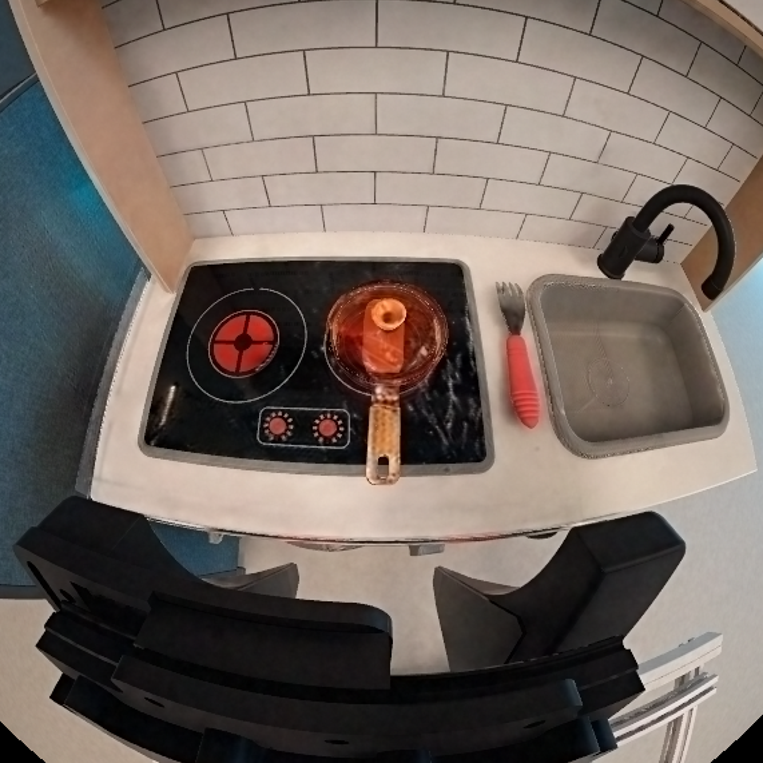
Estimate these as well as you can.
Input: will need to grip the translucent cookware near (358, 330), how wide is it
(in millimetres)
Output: 83 millimetres
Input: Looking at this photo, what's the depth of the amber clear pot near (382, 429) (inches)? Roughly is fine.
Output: 9 inches
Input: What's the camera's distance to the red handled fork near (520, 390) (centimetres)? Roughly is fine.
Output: 26 centimetres
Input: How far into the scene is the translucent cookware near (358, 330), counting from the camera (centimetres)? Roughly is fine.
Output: 25 centimetres
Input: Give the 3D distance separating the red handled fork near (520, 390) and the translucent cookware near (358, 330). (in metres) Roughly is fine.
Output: 0.13 metres
